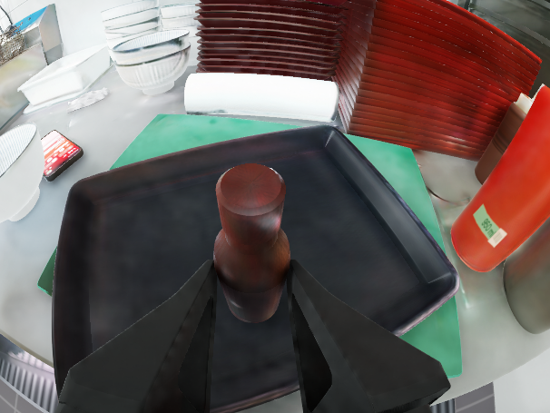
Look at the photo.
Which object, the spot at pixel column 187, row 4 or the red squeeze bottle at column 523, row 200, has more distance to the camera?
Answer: the spot at pixel column 187, row 4
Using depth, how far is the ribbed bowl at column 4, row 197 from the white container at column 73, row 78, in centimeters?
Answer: 45.3 cm
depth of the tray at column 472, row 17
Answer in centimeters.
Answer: 17.2 cm
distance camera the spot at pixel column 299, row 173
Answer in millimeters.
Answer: 259 mm
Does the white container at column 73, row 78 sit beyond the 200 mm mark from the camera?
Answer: yes
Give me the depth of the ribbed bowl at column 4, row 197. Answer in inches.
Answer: 6.2 in
